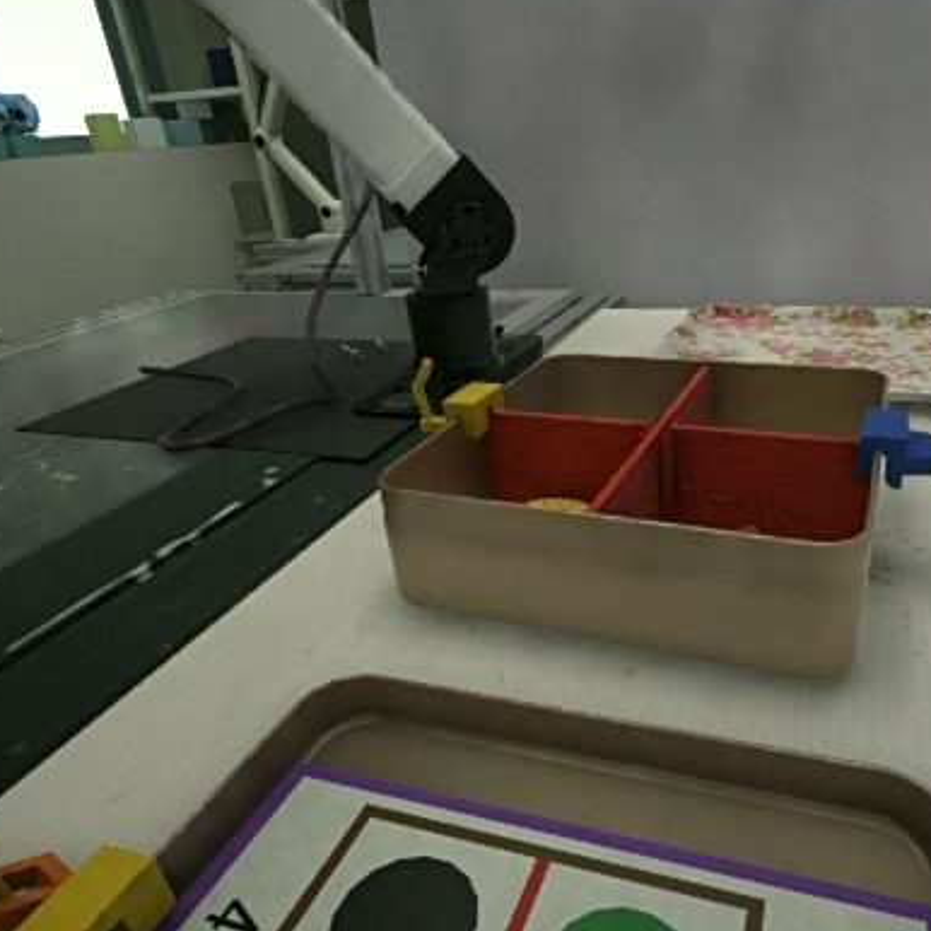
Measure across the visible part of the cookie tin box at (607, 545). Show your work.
Actual size ≈ 17.5 cm
Endpoints: (386, 526), (868, 568)
Size in pixels = √((868 - 386)² + (568 - 526)²) = 484 px
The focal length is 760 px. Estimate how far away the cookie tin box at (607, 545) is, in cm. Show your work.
Depth = focal length · actual size / size in pixels = 760 · 17.5 / 484 = 27.5 cm
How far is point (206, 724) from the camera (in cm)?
25.9
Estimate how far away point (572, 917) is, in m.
0.183
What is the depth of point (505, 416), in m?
0.363
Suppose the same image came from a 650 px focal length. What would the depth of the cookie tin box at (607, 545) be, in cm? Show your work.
Depth = focal length · actual size / size in pixels = 650 · 17.5 / 484 = 23.5 cm
